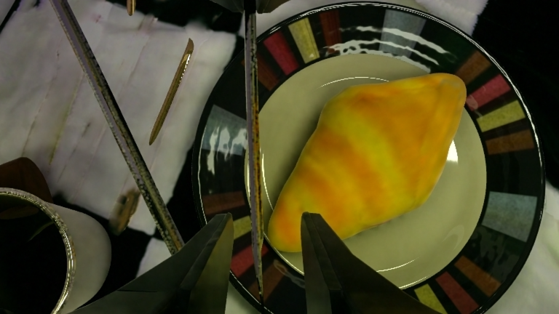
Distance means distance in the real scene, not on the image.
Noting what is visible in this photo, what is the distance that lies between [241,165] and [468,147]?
0.153 m

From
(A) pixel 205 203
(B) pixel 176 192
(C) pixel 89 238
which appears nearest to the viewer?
(C) pixel 89 238

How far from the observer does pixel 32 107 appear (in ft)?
1.066

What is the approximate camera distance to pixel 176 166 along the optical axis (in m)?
0.320

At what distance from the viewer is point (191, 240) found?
118 millimetres

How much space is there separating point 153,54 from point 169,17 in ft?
0.098

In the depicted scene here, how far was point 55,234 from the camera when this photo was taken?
31.2 centimetres

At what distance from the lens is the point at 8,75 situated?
32.8cm

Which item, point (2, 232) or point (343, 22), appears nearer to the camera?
point (2, 232)

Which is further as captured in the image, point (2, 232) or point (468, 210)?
point (468, 210)

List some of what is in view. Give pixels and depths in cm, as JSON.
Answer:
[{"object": "metal utensil", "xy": [169, 97], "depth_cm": 32.6}, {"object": "yellow croissant", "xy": [398, 136], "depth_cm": 26.8}]

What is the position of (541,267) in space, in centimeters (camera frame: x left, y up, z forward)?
(-17.1, -7.2, 31.0)

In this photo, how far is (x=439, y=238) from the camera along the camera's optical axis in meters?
0.311

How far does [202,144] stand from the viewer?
0.302 meters

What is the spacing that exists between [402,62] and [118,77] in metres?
0.196

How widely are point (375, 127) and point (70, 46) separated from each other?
0.720 feet

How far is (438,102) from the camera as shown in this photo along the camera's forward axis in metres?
0.285

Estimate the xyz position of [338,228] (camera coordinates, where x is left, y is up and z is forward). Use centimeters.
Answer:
(-3.5, -4.2, 27.9)
